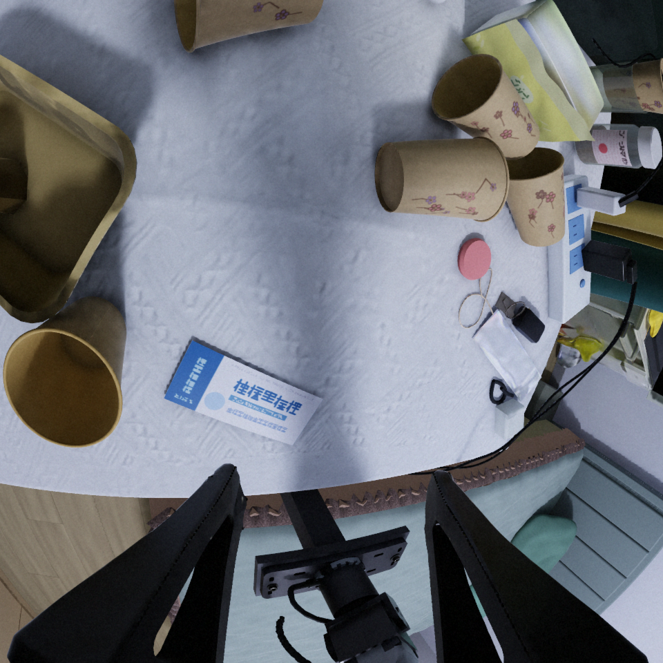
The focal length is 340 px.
If the hand keeps moving straight where it points, how far until the fingertips are level with the brown printed paper cup @ (502, 110)?
[A] 0.071 meters
[B] 0.325 meters
[C] 0.196 meters
[D] 0.117 meters
C

How far away from the fingertips is the plain brown paper cup @ (85, 355)?
[A] 0.208 meters
[B] 0.646 meters
[C] 0.118 meters
[D] 0.366 meters
A

Which would be closer to the fingertips, the pink round disc or point (365, 592)?
[A] the pink round disc
[B] point (365, 592)
A

What is the remaining forward travel for the fingers to reach point (124, 198)?
[A] 0.771 meters
[B] 0.374 meters
[C] 0.088 meters
[D] 0.181 meters
C

How far away along the pointing direction is point (540, 163) from the gripper fingertips?
[A] 0.265 meters
[B] 2.179 meters
[C] 1.080 meters
[D] 0.535 meters
A

distance left right from fingers to the brown printed paper cup @ (502, 110)?
[A] right 0.120 meters
[B] left 0.120 meters
A

In the photo, does point (540, 163) appear to the left of the hand?
[A] Yes
[B] No
B

left shift needed to align gripper with point (124, 198)?
[A] Yes
[B] No
A

